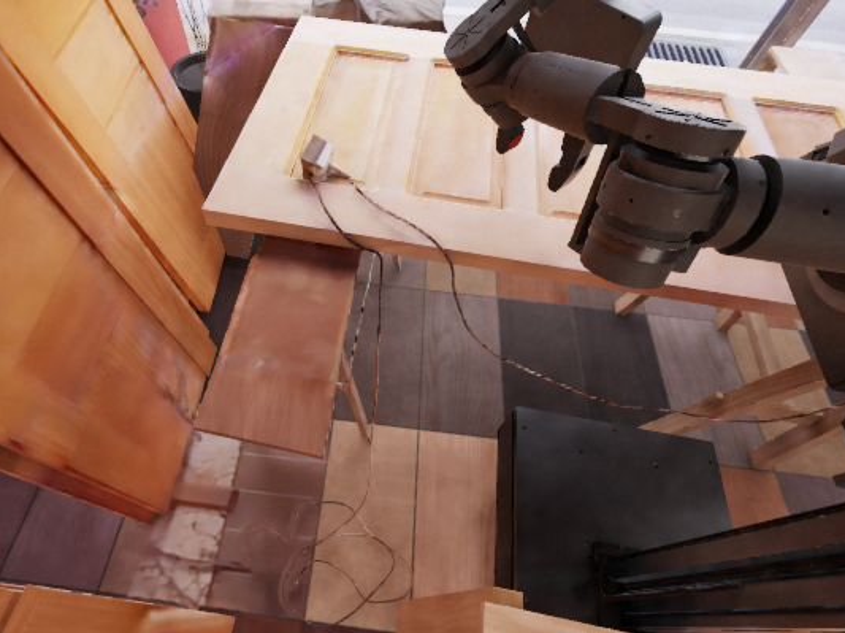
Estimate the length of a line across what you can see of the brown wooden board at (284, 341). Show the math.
Physical size ≈ 21.3 cm
Edge pixels: (226, 328), (342, 354)
Size in the image = √((342 - 226)² + (354 - 328)²) = 119 px
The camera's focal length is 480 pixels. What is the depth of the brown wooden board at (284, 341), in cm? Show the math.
Distance = focal length · physical size / size in the image = 480 · 21.3 / 119 = 85.9 cm
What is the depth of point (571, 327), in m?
1.922
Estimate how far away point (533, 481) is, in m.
1.184
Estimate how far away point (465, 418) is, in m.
1.704
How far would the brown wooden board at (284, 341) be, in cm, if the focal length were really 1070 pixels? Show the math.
Distance = focal length · physical size / size in the image = 1070 · 21.3 / 119 = 191.5 cm
